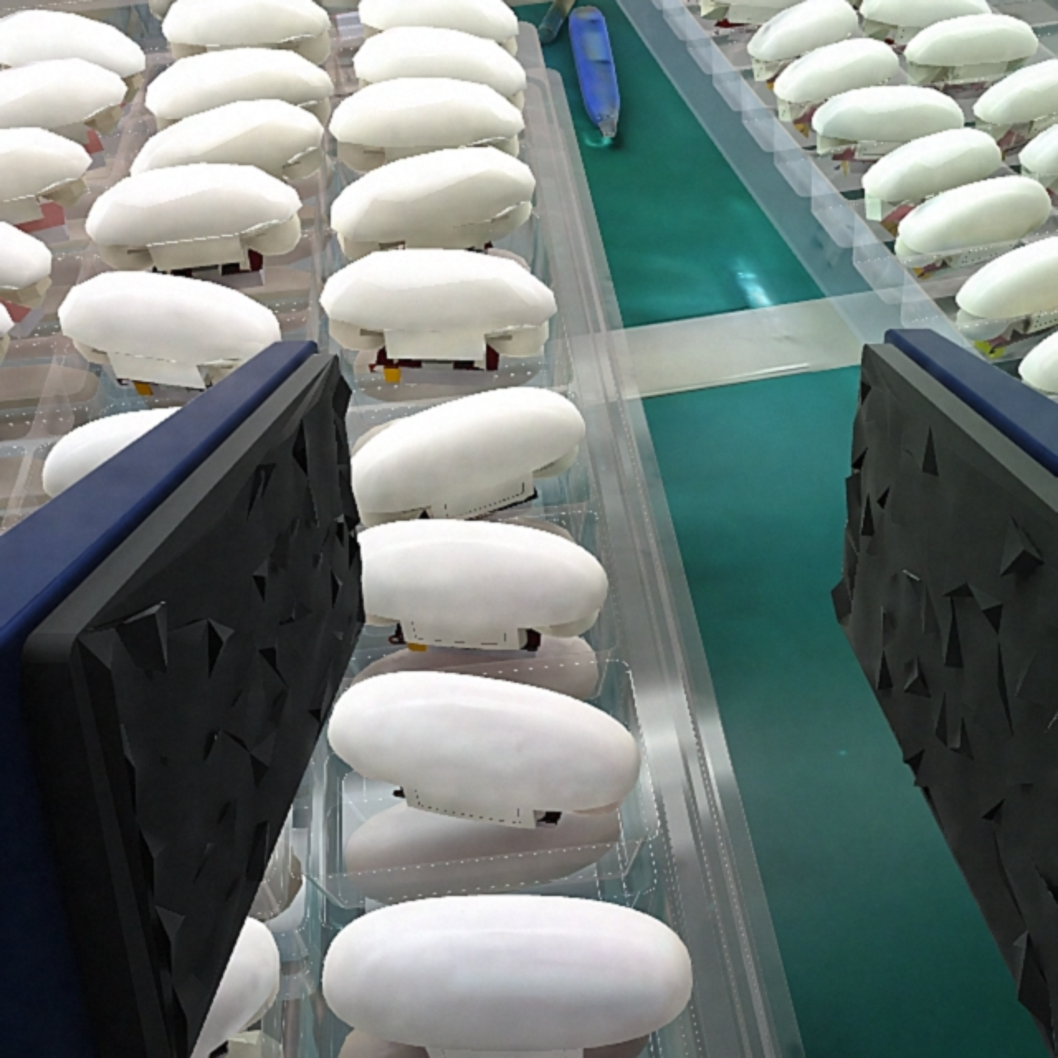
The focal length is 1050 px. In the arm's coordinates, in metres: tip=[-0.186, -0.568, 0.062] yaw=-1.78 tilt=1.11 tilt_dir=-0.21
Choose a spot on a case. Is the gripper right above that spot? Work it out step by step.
Case: at (493, 979)
Going straight down, the gripper lands at: (595, 933)
Error right in the image ~ -0.017 m
Error up in the image ~ -0.008 m
Image right, in the arm's axes = (cos(yaw), sin(yaw)) = (cos(-1.78), sin(-1.78)) = (-0.208, -0.978)
Image up, in the arm's axes = (-sin(yaw), cos(yaw)) = (0.978, -0.208)
Move = error right * image right + error up * image up = -0.017 * (-0.208, -0.978) + (-0.008) * (0.978, -0.208) = (-0.004, 0.018) m
Target = tip + move = (-0.186, -0.568) + (-0.004, 0.018) = (-0.190, -0.550) m
Distance to move = sqrt((-0.004)**2 + 0.018**2) = 0.018 m
Lined up (within 0.02 m)? 0.018 < 0.02, so yes
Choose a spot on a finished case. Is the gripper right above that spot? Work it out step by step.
Finished case: at (967, 207)
Going straight down, the gripper lands at: (595, 933)
Error right in the image ~ 0.135 m
Error up in the image ~ 0.272 m
Image right, in the arm's axes = (cos(yaw), sin(yaw)) = (cos(-1.78), sin(-1.78)) = (-0.208, -0.978)
Image up, in the arm's axes = (-sin(yaw), cos(yaw)) = (0.978, -0.208)
Move = error right * image right + error up * image up = 0.135 * (-0.208, -0.978) + 0.272 * (0.978, -0.208) = (0.238, -0.189) m
Target = tip + move = (-0.186, -0.568) + (0.238, -0.189) = (0.052, -0.757) m
Distance to move = sqrt(0.238**2 + (-0.189)**2) = 0.304 m
Lined up (within 0.02 m)? 0.304 >= 0.02, so no
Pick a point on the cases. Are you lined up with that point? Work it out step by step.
Cases: at (181, 324)
Going straight down, the gripper lands at: (595, 933)
Error right in the image ~ -0.103 m
Error up in the image ~ 0.148 m
Image right, in the arm's axes = (cos(yaw), sin(yaw)) = (cos(-1.78), sin(-1.78)) = (-0.208, -0.978)
Image up, in the arm's axes = (-sin(yaw), cos(yaw)) = (0.978, -0.208)
Move = error right * image right + error up * image up = -0.103 * (-0.208, -0.978) + 0.148 * (0.978, -0.208) = (0.166, 0.070) m
Target = tip + move = (-0.186, -0.568) + (0.166, 0.070) = (-0.020, -0.498) m
Distance to move = sqrt(0.166**2 + 0.070**2) = 0.180 m
Lined up (within 0.02 m)? 0.180 >= 0.02, so no
